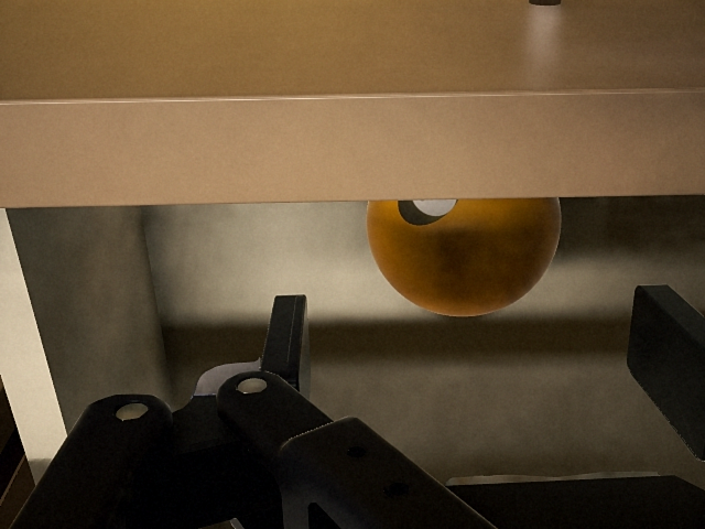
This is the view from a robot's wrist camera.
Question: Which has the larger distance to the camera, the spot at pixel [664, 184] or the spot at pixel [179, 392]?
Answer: The spot at pixel [179, 392].

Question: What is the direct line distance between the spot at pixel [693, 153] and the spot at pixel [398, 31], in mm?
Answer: 67 millimetres.

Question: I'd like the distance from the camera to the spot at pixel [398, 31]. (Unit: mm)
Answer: 157 millimetres.

